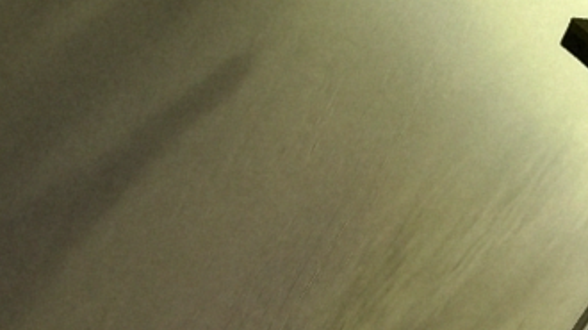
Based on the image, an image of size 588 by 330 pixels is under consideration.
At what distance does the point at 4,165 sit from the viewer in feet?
1.055

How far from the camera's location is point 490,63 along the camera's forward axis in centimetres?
60.4

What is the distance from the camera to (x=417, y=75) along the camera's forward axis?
1.739 ft

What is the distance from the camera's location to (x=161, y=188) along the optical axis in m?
0.400

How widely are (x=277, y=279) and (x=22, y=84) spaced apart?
250 millimetres

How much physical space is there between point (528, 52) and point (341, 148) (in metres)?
0.164

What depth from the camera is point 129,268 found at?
1.372 ft

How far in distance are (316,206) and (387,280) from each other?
0.589ft

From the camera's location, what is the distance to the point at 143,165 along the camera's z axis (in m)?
0.381

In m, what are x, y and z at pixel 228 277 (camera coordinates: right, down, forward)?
(-0.020, 0.036, 0.497)

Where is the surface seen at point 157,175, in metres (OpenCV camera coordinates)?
(-0.034, 0.003, 0.393)

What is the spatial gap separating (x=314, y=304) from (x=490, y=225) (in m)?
0.239

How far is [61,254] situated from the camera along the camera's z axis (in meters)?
0.375

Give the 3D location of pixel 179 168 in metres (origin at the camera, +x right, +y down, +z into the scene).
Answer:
(-0.029, 0.001, 0.402)

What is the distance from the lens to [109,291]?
1.368 ft

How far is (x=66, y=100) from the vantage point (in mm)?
326
